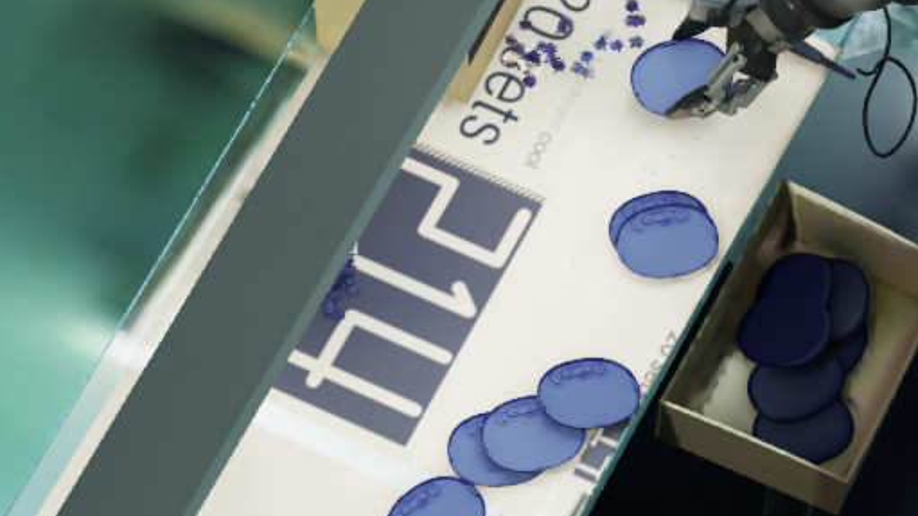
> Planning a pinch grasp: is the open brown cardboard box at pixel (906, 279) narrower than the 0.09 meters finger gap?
No
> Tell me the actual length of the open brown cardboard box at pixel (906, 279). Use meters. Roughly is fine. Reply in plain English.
It comes to about 0.2 meters.
